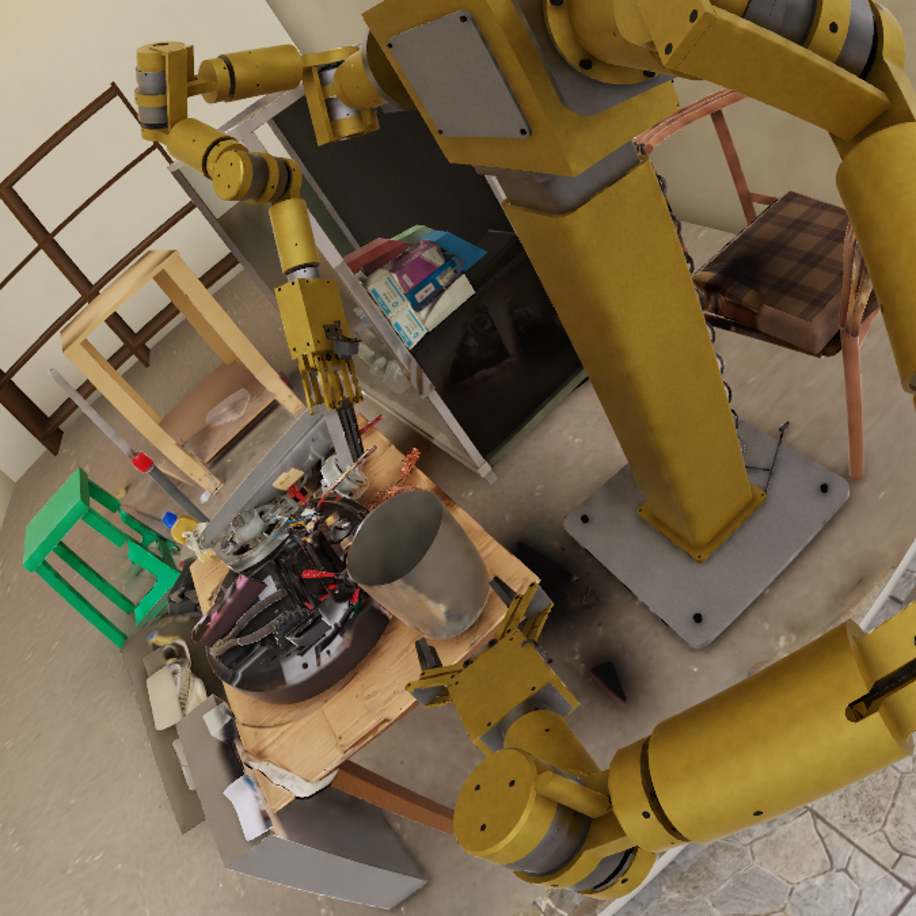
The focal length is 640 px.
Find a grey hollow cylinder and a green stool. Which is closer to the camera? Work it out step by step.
Grey hollow cylinder: at (387, 558), depth ≈ 78.0 cm
Green stool: at (41, 525), depth ≈ 162.1 cm
Compare the depths: 78.0 < 162.1
Closer to the camera: grey hollow cylinder
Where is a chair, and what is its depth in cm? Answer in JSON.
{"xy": [850, 339], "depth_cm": 87.2}
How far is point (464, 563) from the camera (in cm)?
71.7
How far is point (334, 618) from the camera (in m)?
0.791
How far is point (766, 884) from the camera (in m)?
0.782
